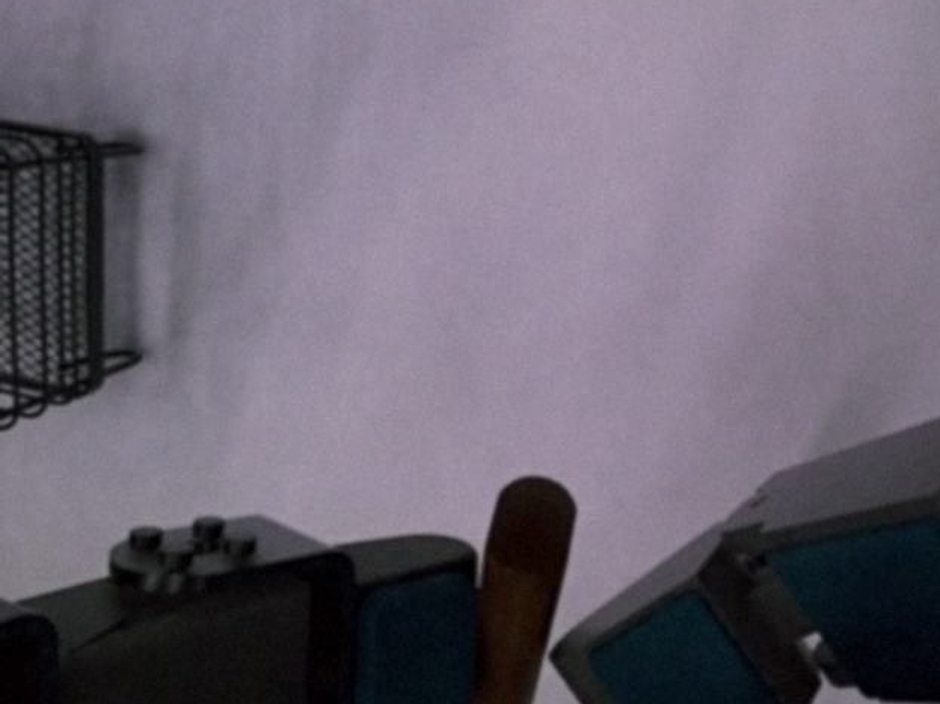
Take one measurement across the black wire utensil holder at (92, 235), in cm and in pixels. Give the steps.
Physical size ≈ 7.8 cm
Opposite edges: (71, 130), (71, 402)
Size in the image = 402 − 130 = 272 px
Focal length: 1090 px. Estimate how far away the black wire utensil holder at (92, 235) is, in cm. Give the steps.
Distance from the camera = focal length × physical size ÷ size in the image = 1090 × 7.8 ÷ 272 = 31.3 cm
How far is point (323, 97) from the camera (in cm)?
31.5
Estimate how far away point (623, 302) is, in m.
0.306
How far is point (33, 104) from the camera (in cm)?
33.9
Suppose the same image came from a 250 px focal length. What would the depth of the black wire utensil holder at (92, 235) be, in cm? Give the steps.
Distance from the camera = focal length × physical size ÷ size in the image = 250 × 7.8 ÷ 272 = 7.2 cm
